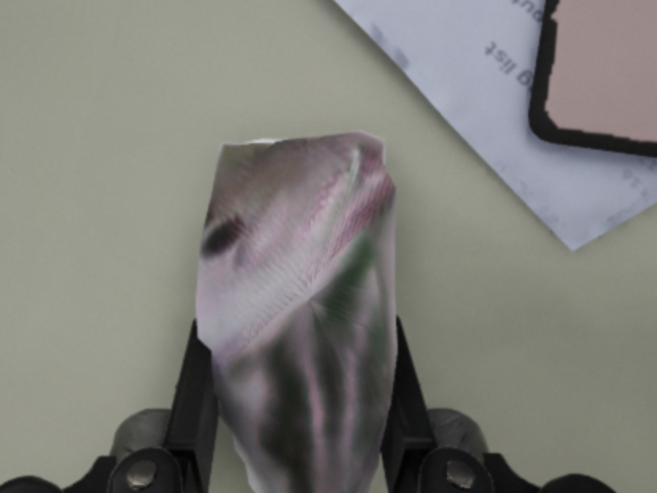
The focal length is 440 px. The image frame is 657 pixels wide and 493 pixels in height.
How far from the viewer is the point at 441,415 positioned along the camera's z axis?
0.092 m

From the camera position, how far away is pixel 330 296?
0.299 ft

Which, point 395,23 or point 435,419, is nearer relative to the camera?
point 435,419

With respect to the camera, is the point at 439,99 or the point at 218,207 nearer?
the point at 218,207

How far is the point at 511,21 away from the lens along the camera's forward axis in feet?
0.565

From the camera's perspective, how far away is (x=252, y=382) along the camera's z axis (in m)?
0.098

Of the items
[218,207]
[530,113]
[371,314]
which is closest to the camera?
[371,314]

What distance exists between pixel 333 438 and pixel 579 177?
13.0 cm

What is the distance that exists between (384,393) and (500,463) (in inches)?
0.96

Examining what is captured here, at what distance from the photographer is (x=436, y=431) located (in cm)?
8.9

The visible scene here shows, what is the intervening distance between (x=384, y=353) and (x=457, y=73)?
0.396ft

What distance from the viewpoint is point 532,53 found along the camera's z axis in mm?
171

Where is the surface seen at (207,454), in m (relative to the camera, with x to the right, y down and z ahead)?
(-0.027, 0.046, 0.095)

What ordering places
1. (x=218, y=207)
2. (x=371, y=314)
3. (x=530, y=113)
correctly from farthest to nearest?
(x=530, y=113)
(x=218, y=207)
(x=371, y=314)

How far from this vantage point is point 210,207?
0.110 metres

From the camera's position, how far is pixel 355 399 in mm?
91

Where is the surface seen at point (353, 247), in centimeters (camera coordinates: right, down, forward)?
(0.5, 0.0, 9.1)

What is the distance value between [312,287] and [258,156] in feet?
0.125

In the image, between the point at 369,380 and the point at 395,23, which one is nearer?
the point at 369,380

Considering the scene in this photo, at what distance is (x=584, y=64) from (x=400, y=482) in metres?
0.154

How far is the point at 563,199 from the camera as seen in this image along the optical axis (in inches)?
6.44

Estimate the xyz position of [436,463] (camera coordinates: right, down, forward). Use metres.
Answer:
(0.019, 0.039, 0.080)

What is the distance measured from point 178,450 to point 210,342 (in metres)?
0.025
